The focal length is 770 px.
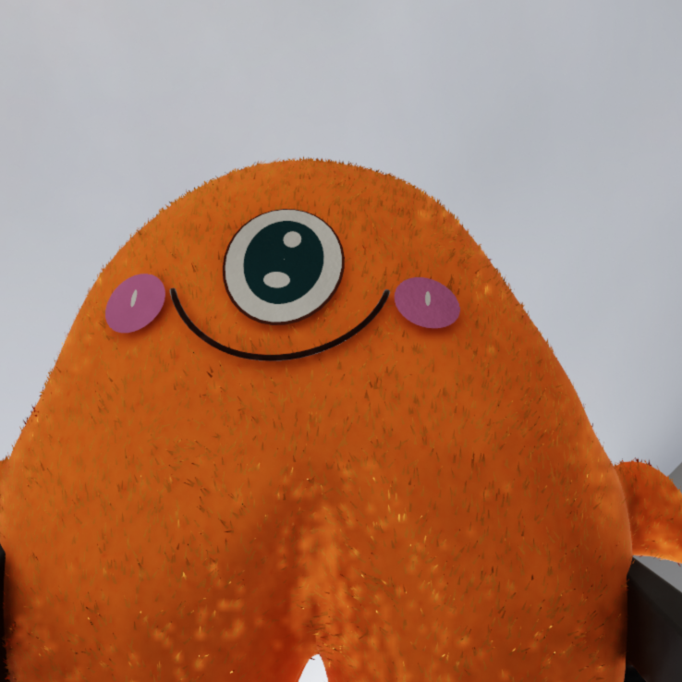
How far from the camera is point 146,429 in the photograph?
0.09 meters

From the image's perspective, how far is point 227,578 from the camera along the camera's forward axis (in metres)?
0.09

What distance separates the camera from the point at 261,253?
0.333 ft

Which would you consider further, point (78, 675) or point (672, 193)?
point (672, 193)

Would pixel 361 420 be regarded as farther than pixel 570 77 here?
No

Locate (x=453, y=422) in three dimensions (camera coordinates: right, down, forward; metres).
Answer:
(0.013, 0.010, 0.090)

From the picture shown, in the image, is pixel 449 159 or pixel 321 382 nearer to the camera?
pixel 321 382

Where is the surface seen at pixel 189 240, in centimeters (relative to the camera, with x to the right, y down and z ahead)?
(-2.1, -1.4, 10.5)

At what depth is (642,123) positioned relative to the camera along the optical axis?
4.143 feet

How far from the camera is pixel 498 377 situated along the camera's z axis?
9.5cm

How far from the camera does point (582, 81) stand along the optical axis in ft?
3.70

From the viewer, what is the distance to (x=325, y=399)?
0.09m

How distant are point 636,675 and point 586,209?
1278mm

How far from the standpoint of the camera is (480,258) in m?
0.12

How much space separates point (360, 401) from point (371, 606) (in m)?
0.02

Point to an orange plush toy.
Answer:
(276, 375)

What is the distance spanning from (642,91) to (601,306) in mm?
413

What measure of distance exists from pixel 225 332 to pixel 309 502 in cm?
2.4
